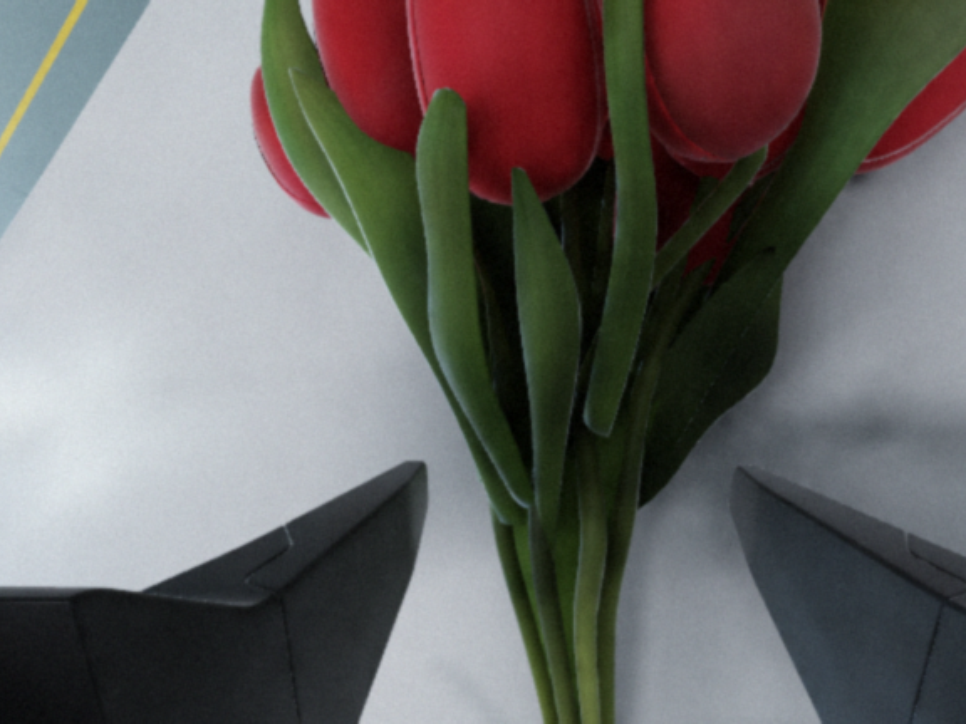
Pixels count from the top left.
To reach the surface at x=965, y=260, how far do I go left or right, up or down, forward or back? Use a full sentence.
Measured from the fingertips in the gripper frame, the surface at x=965, y=260 lies 8.0 centimetres to the right, 4.5 centimetres up and 1.3 centimetres forward.
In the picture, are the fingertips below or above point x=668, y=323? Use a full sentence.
The fingertips appear below point x=668, y=323 in the picture.
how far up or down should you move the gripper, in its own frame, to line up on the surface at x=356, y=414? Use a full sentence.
The gripper's vertical error to the surface at x=356, y=414, expressed in its own frame, is 1.6 centimetres down.
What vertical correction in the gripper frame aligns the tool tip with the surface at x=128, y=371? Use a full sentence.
The TCP, moving up or down in the tool frame to center on the surface at x=128, y=371, needs to go 2.1 centimetres down.
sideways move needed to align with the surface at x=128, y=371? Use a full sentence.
In the left-right direction, the surface at x=128, y=371 is displaced from the claw by 20.8 centimetres to the left.
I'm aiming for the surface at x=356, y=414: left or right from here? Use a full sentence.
Relative to the gripper, the surface at x=356, y=414 is on the left.
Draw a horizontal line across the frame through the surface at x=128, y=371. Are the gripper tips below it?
Yes.
